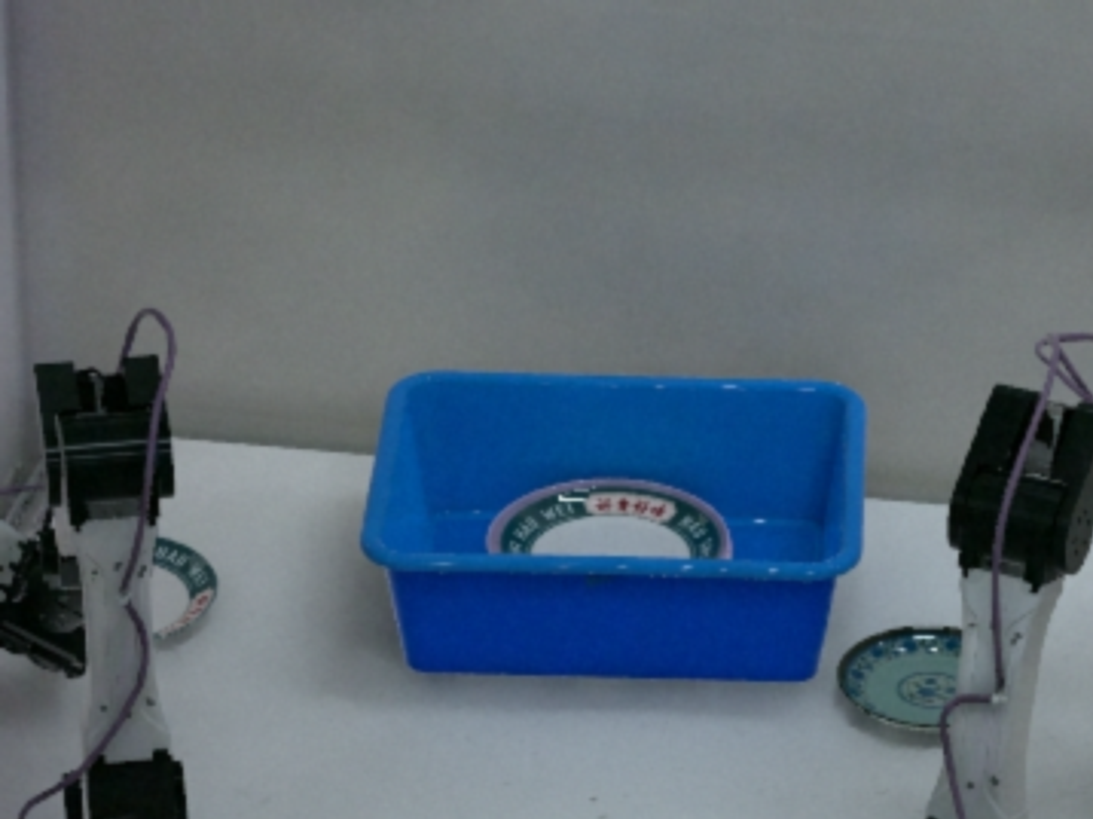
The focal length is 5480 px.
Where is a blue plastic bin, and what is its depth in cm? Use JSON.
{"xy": [783, 469], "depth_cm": 457.5}
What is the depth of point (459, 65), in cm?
453.6
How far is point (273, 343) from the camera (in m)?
4.698
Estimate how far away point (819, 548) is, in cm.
455.5
